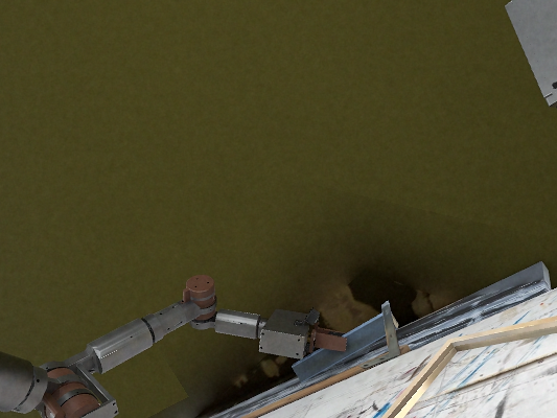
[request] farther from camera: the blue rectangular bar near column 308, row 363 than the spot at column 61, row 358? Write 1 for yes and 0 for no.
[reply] 0
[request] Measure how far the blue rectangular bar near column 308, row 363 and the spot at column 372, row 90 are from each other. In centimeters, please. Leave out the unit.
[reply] 54.1
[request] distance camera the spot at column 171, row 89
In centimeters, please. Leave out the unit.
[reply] 113.7
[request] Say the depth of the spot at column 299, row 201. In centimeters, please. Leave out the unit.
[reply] 107.0
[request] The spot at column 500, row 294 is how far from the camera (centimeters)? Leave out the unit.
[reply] 87.1
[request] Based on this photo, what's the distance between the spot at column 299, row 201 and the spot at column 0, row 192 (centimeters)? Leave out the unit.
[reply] 90.7
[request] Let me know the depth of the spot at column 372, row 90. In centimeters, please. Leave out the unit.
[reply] 95.7
